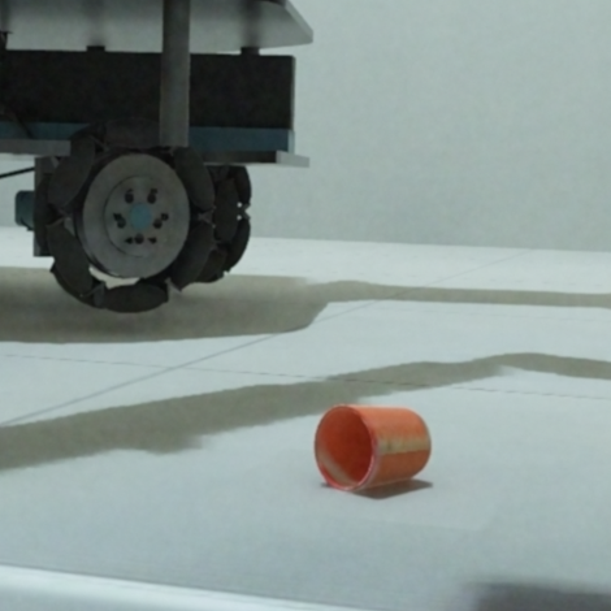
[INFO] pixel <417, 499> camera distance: 495 mm.
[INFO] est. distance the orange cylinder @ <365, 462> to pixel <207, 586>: 156 mm.
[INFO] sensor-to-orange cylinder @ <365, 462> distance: 530 mm.
